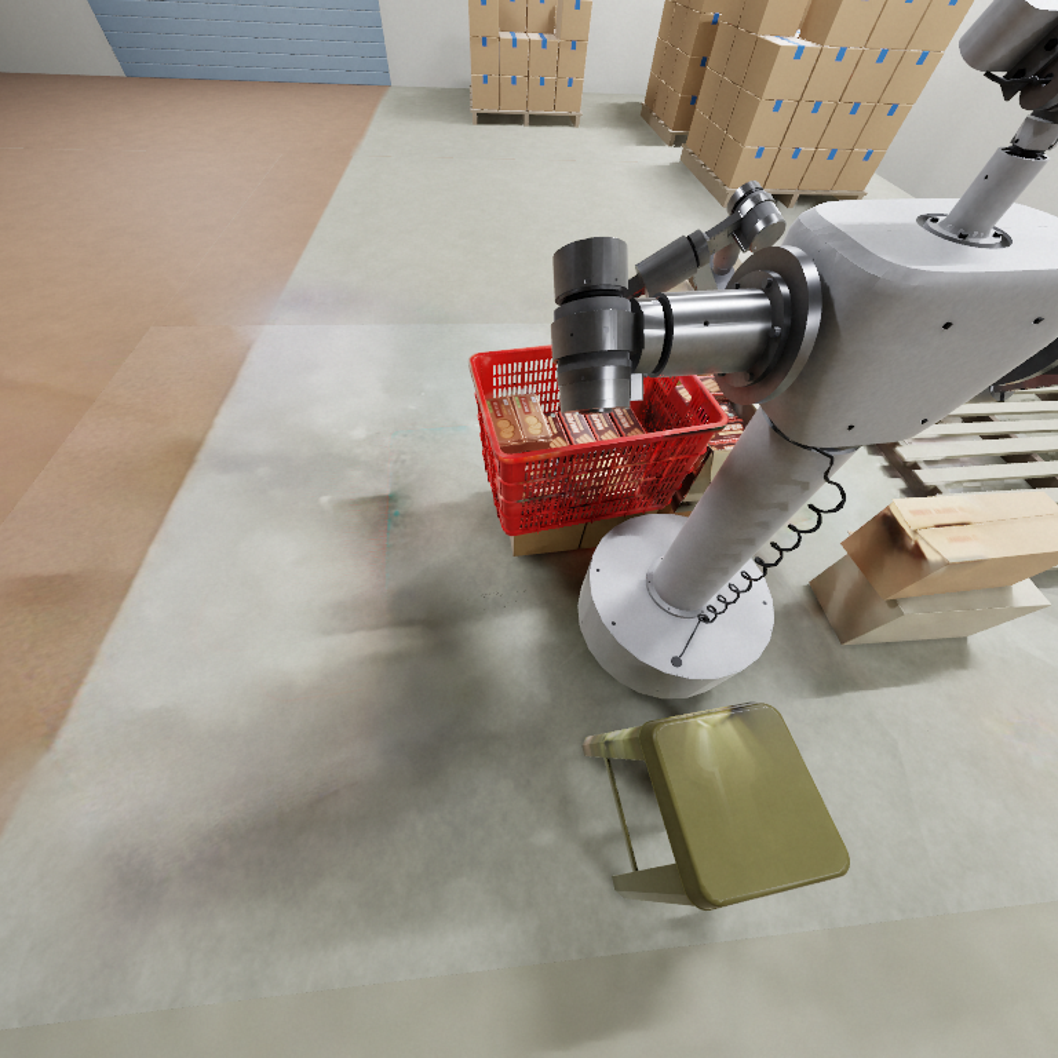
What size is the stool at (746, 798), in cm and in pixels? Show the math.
Real size ≈ 41.5 cm
Edges: (621, 830), (814, 782)
Size in the image = √((814 − 621)² + (830 − 782)²) = 199 px
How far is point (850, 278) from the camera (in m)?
0.416
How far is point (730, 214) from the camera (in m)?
0.746
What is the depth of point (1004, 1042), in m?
0.884
